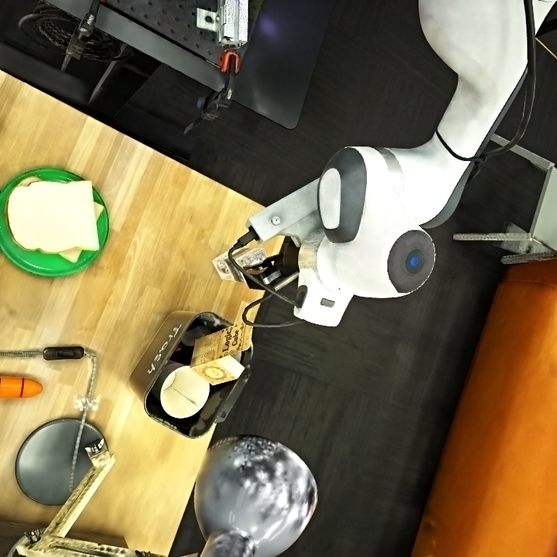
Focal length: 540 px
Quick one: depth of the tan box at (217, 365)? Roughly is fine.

0.9 meters

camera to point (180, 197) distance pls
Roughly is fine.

1.0 meters

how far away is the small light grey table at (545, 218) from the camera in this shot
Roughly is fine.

2.1 meters

